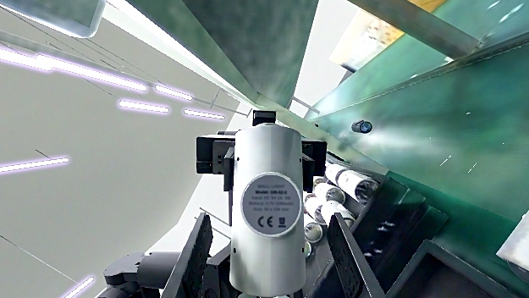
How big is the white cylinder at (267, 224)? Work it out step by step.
True span ≈ 10.4 cm
Edges: (267, 122), (267, 297)
Span in the image = 297 − 122 = 175 px
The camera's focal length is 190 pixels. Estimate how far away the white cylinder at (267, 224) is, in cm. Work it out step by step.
Depth = focal length × true span ÷ span in the image = 190 × 10.4 ÷ 175 = 11.3 cm
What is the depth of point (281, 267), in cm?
11.0
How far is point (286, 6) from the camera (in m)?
0.38
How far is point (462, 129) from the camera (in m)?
0.38
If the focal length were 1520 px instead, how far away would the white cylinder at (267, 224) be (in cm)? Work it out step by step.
Depth = focal length × true span ÷ span in the image = 1520 × 10.4 ÷ 175 = 90.3 cm
